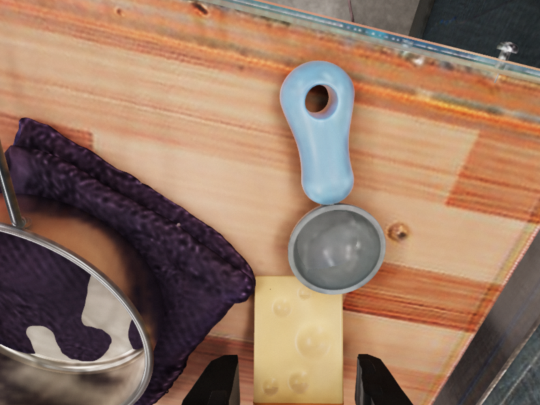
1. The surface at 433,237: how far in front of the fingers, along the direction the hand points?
The surface at 433,237 is 6 mm ahead.
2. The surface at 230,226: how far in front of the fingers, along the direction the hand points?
The surface at 230,226 is 6 mm ahead.
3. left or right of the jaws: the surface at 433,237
Hmm, right.
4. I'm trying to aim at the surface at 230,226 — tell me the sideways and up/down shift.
28 mm left and 66 mm up.
